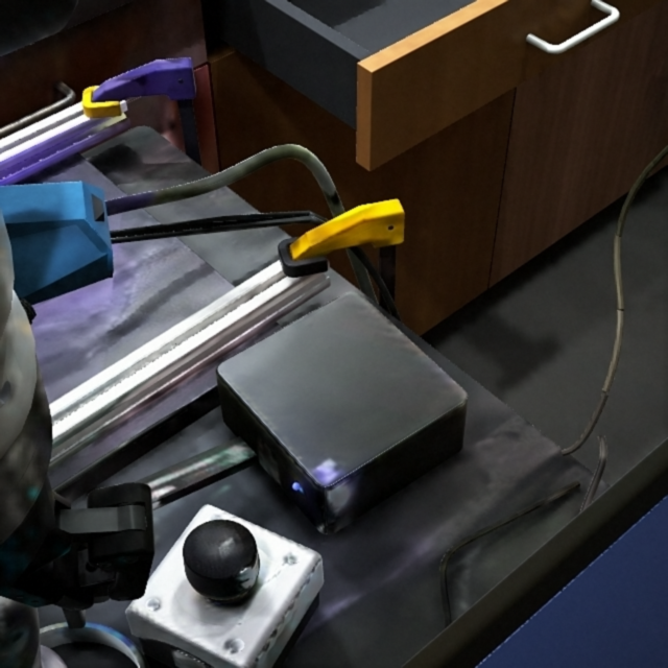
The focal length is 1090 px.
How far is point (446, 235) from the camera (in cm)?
164.1
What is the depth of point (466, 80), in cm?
101.2
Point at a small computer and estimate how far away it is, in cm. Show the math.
Position in the image: (336, 418)
Edges: (290, 323), (399, 490)
Apparent size = √((399 − 290)² + (490 − 323)²) = 199 px
Physical size ≈ 12.7 cm
Distance from the camera = focal length × physical size ÷ apparent size = 1090 × 12.7 ÷ 199 = 69.6 cm
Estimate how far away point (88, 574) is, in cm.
42.8
